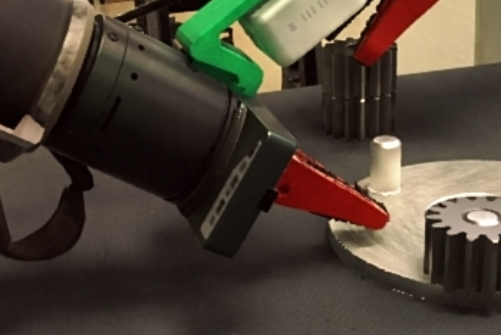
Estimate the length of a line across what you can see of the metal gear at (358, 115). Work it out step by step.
Physical size ≈ 4.2 cm
Opposite edges: (323, 116), (396, 115)
Apparent size = √((396 − 323)² + (116 − 115)²) = 73 px
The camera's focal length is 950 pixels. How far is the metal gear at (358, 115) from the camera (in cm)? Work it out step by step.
Depth = focal length × physical size ÷ apparent size = 950 × 4.2 ÷ 73 = 54.7 cm
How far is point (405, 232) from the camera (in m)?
0.423
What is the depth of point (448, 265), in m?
0.367
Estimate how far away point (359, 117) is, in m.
0.543
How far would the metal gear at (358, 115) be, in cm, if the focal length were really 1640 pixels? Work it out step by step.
Depth = focal length × physical size ÷ apparent size = 1640 × 4.2 ÷ 73 = 94.4 cm
